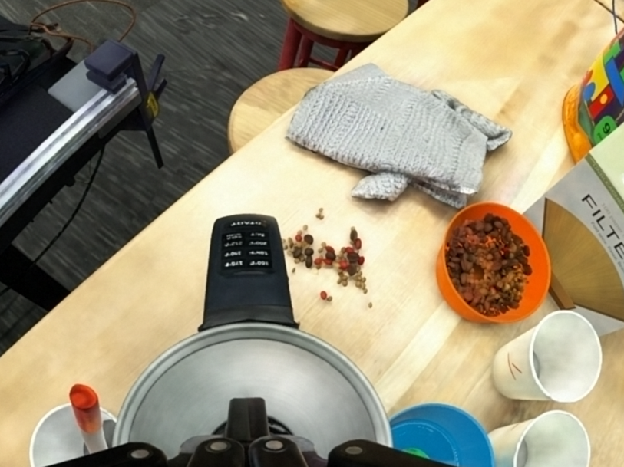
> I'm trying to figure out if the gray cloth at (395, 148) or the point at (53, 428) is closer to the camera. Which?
The point at (53, 428).
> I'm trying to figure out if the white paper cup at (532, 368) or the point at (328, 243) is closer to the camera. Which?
The white paper cup at (532, 368).
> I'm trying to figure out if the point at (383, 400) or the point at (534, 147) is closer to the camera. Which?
The point at (383, 400).
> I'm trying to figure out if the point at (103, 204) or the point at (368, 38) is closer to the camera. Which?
The point at (368, 38).
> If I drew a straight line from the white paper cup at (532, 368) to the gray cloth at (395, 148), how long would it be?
0.254 m.
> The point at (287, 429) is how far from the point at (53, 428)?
0.221 m.
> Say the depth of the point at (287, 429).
0.173 m.
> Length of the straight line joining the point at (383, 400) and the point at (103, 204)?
1.332 m.
